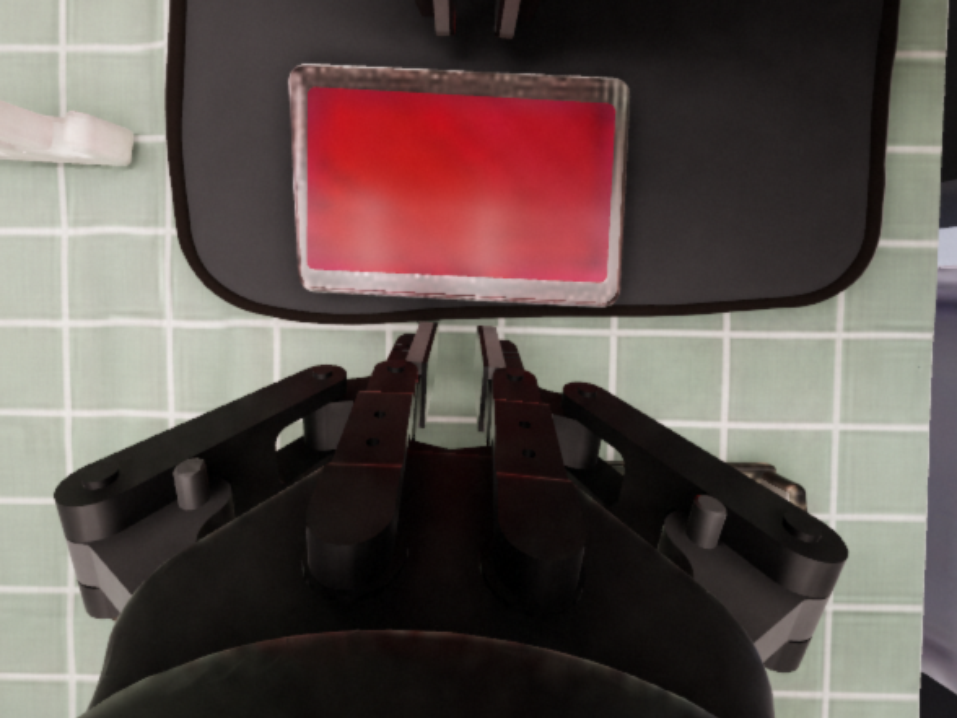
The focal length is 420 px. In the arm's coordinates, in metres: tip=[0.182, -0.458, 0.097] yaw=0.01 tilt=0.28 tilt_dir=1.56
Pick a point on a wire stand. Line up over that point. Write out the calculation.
Wire stand: at (17, 137)
Where the gripper would land: (456, 347)
Error right in the picture ≈ -0.164 m
Error up in the picture ≈ 0.070 m
Picture right, in the arm's axes = (cos(yaw), sin(yaw)) = (cos(0.01), sin(0.01)) = (1.000, 0.010)
Picture up, in the arm's axes = (-sin(yaw), cos(yaw)) = (-0.010, 1.000)
Move = error right × picture right + error up × picture up = -0.164 × (1.000, 0.010) + 0.070 × (-0.010, 1.000) = (-0.165, 0.068) m
New position = tip + move = (0.182, -0.458) + (-0.165, 0.068) = (0.017, -0.390) m
Distance to move = √((-0.165)² + 0.068²) = 0.178 m
Already lined up (within 0.02 m)? 0.178 ≥ 0.02, so no
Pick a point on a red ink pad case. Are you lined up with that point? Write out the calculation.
Red ink pad case: at (555, 175)
Where the gripper would land: (456, 347)
Error right in the picture ≈ 0.034 m
Error up in the picture ≈ 0.071 m
Picture right, in the arm's axes = (cos(yaw), sin(yaw)) = (cos(0.01), sin(0.01)) = (1.000, 0.010)
Picture up, in the arm's axes = (-sin(yaw), cos(yaw)) = (-0.010, 1.000)
Move = error right × picture right + error up × picture up = 0.034 × (1.000, 0.010) + 0.071 × (-0.010, 1.000) = (0.033, 0.071) m
New position = tip + move = (0.182, -0.458) + (0.033, 0.071) = (0.215, -0.387) m
Distance to move = √(0.033² + 0.071²) = 0.078 m
Lined up (within 0.02 m)? 0.078 ≥ 0.02, so no
